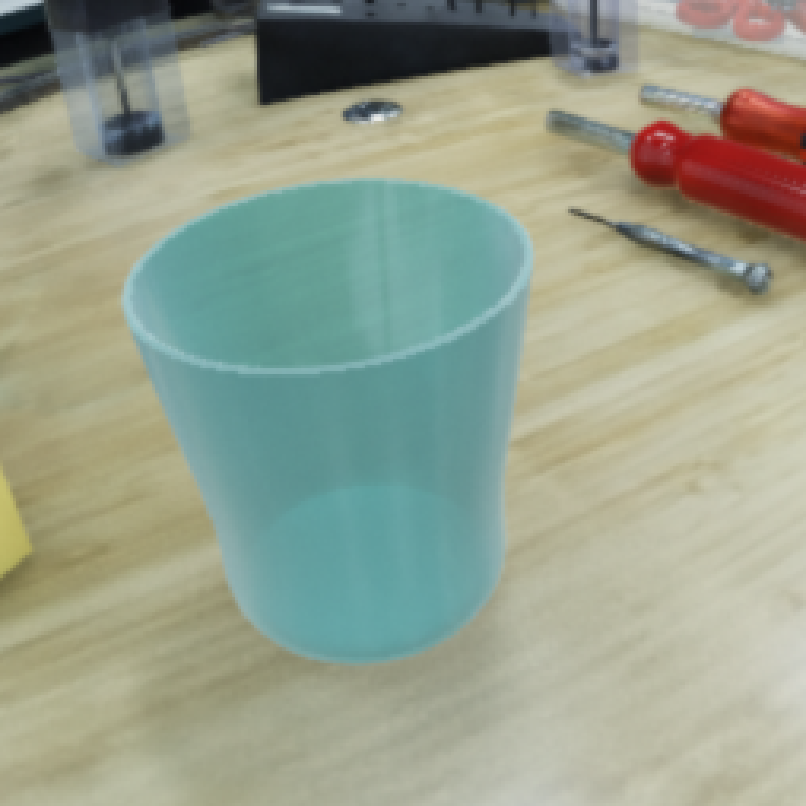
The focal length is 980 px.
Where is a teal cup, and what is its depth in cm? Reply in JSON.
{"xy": [318, 449], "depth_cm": 15.7}
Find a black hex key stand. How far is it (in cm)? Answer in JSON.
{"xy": [433, 36], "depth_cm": 52.8}
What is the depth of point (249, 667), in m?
0.20
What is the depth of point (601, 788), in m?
0.17
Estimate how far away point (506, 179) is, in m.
0.40
